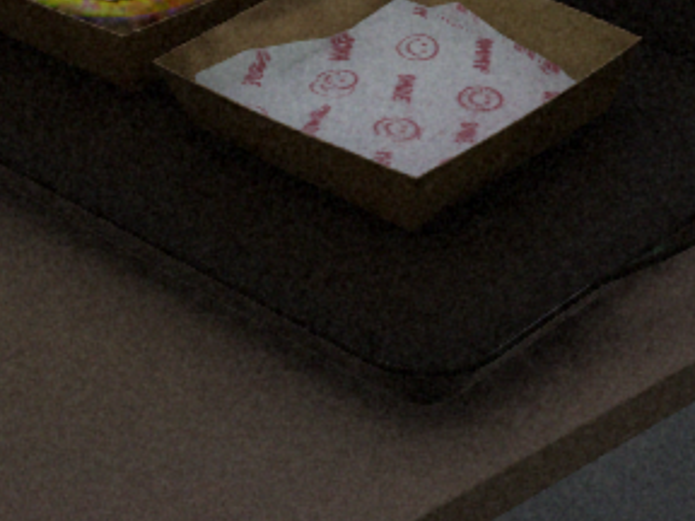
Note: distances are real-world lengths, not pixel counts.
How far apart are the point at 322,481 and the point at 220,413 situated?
48 millimetres

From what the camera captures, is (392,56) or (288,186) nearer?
(288,186)

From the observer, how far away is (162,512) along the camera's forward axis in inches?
26.90

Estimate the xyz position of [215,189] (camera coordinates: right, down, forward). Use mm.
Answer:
(-50, -27, 832)

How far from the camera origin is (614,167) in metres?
0.849

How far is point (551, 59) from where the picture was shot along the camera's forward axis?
0.896 metres

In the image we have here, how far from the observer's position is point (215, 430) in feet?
2.352

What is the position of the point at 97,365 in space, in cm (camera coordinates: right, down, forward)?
(-8.4, 3.5, 74.5)

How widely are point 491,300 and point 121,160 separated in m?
0.164

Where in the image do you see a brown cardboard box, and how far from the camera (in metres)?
(324,6), 0.915 metres

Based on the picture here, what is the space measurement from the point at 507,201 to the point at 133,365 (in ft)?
0.545

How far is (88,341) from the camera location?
75.7 cm

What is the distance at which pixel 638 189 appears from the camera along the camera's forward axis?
2.744 feet

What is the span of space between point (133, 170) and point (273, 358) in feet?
0.420

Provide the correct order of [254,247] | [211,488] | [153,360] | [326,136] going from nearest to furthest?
1. [211,488]
2. [153,360]
3. [254,247]
4. [326,136]

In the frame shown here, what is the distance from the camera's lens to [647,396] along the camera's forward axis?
74.1cm

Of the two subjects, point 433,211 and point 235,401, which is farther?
point 433,211

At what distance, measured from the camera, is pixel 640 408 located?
29.20 inches
